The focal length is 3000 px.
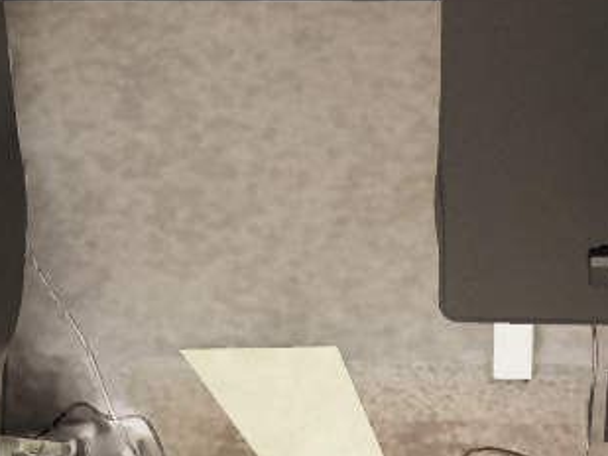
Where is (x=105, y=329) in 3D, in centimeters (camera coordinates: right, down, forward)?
(-36.2, 18.4, 547.2)

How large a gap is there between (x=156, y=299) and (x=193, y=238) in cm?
13.0

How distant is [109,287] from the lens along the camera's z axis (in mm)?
5478

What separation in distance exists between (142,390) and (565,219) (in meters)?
1.222

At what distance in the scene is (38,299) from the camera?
18.035ft

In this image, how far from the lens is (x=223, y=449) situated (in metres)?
5.416

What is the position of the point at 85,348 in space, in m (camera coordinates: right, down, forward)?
(-0.397, 0.220, 5.465)

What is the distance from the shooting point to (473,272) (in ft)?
14.757

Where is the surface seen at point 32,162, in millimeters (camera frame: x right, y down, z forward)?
(-499, -121, 5524)

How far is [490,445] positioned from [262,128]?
0.708m

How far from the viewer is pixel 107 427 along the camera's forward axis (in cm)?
545.4

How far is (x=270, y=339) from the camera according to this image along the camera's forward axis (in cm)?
542.2

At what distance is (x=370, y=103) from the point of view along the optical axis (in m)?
5.435

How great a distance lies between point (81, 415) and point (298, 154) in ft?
2.023

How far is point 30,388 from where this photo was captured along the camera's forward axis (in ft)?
17.990

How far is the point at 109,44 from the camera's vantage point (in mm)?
5523

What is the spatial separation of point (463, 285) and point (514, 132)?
0.243 m

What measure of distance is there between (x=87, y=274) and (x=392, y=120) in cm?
62.4
